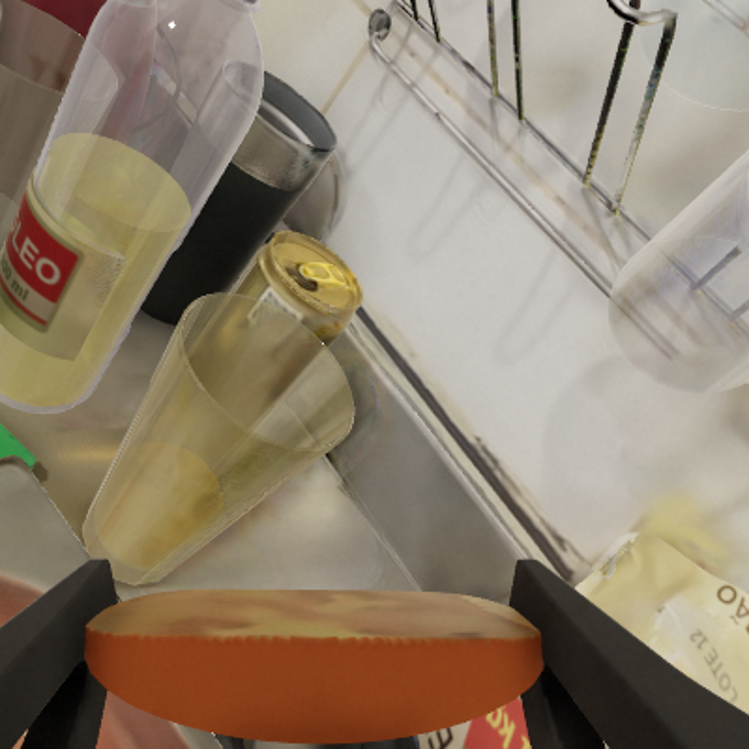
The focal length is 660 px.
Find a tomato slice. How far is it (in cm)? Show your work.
Pixel: (214, 669)
Edge pixels: (88, 666), (543, 666)
Size in pixels = 543 - 88 = 455 px
Actual size ≈ 6.1 cm
Distance = focal length · actual size / size in pixels = 660 · 6.1 / 455 = 8.8 cm
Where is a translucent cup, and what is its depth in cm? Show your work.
Pixel: (253, 401)
Edge pixels: (89, 507), (315, 335)
Size in pixels = √((315 - 89)² + (507 - 335)²) = 284 px
Actual size ≈ 13.7 cm
Distance = focal length · actual size / size in pixels = 660 · 13.7 / 284 = 31.8 cm
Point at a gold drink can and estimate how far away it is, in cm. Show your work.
Pixel: (323, 274)
Edge pixels: (255, 255), (354, 312)
Size in pixels = √((354 - 255)² + (312 - 255)²) = 114 px
Actual size ≈ 5.5 cm
Distance = focal length · actual size / size in pixels = 660 · 5.5 / 114 = 31.8 cm
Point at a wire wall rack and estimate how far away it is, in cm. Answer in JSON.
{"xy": [630, 14], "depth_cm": 19.4}
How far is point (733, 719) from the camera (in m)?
0.062
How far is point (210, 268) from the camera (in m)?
0.446
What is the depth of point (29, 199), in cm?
29.4
